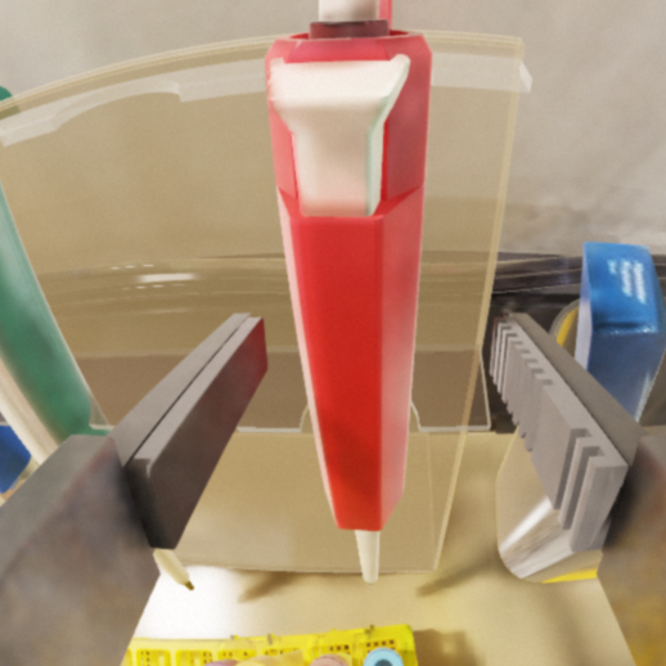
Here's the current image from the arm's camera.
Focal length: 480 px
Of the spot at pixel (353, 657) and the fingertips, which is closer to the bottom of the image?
The spot at pixel (353, 657) is nearer the bottom of the image than the fingertips.
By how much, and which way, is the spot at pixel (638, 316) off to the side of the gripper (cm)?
The lateral shift required before the jaws line up with the spot at pixel (638, 316) is 7.7 cm to the right.
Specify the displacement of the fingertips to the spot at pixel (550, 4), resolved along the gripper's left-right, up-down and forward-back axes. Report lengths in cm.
The displacement from the fingertips to the spot at pixel (550, 4) in the end-effector frame is 5.3 cm to the right, 9.4 cm up and 6.1 cm forward.
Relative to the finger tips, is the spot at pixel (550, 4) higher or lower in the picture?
In the picture, the spot at pixel (550, 4) appears higher than the finger tips.
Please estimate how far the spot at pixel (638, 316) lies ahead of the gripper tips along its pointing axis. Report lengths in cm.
Counting only the direction the gripper points, the spot at pixel (638, 316) is ahead of the jaw tips by 3.5 cm.
